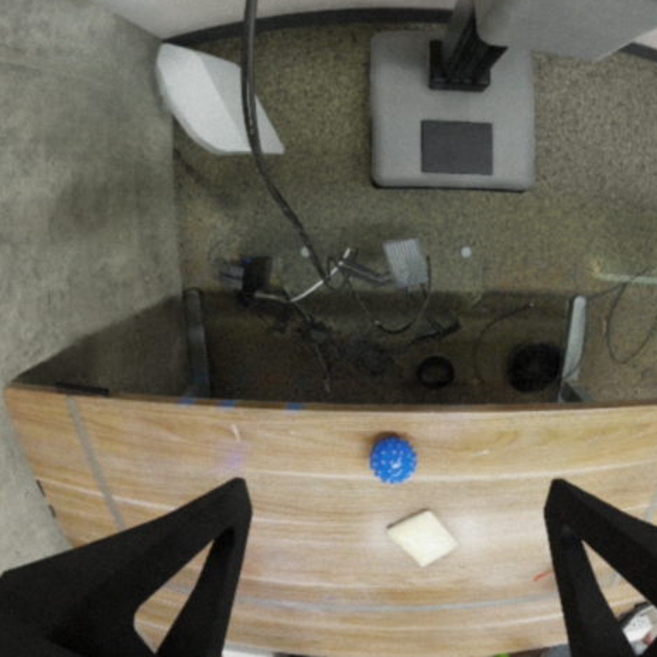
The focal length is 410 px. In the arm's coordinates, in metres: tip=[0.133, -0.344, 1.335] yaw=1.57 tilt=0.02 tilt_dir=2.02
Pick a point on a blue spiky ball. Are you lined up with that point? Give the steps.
Blue spiky ball: pixel (392, 459)
Going straight down, the gripper lands at: (389, 221)
Offset right in the picture ≈ 0.000 m
Offset up in the picture ≈ -0.237 m
Picture right, in the arm's axes = (cos(yaw), sin(yaw)) = (cos(1.57), sin(1.57)) = (0.001, 1.000)
Picture up, in the arm's axes = (-sin(yaw), cos(yaw)) = (-1.000, 0.001)
Move = offset right · picture right + offset up · picture up = 0.000 · (0.001, 1.000) + (-0.237) · (-1.000, 0.001) = (0.237, 0.000) m
Target = tip + move = (0.133, -0.344) + (0.237, 0.000) = (0.370, -0.344) m
Length of the move = √(0.237² + 0.000²) = 0.237 m
Lined up (within 0.02 m)? 0.237 ≥ 0.02, so no
